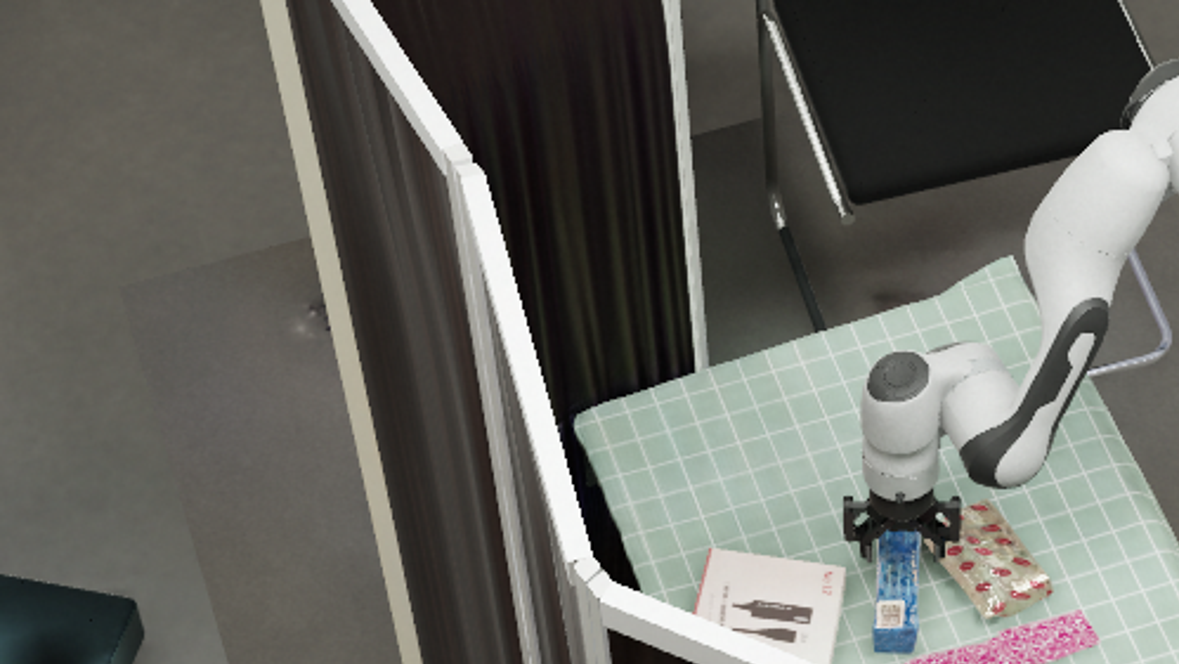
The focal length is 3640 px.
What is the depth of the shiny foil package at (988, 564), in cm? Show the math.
Actual size ~ 9.1 cm
Edges: (961, 585), (1020, 541)
Size in pixels = sqrt((1020 - 961)**2 + (585 - 541)**2) = 74 px
Distance = focal length * actual size / size in pixels = 3640 * 9.1 / 74 = 447.6 cm
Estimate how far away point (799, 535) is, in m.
4.414
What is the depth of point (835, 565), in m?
4.337
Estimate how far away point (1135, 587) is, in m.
4.346
